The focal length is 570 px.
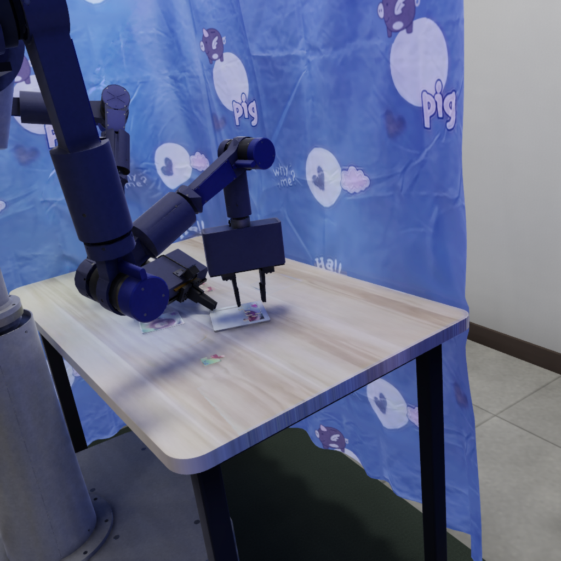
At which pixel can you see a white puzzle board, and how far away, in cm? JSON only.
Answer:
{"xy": [223, 316], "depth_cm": 113.5}

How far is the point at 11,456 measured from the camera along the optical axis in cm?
104.7

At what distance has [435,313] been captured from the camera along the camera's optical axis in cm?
103.8

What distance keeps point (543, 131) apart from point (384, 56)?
1.184 metres

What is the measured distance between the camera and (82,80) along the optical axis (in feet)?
2.168

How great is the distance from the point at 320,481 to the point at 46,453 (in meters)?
0.913

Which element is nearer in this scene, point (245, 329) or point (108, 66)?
point (245, 329)

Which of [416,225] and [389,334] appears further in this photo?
[416,225]

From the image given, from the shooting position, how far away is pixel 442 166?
0.977 meters

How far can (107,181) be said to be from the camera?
70.8 centimetres

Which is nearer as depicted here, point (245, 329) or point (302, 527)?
point (245, 329)

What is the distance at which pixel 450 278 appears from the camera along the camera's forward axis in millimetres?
1039

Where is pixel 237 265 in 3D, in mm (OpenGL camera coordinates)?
(-82, 29, -1077)

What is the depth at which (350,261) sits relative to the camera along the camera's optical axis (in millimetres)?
1256

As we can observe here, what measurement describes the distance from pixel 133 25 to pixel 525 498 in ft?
5.484

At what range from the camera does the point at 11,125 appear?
1.404 meters

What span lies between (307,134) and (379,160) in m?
0.227

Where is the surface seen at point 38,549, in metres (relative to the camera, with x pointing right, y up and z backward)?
(-0.475, -0.529, -1.113)
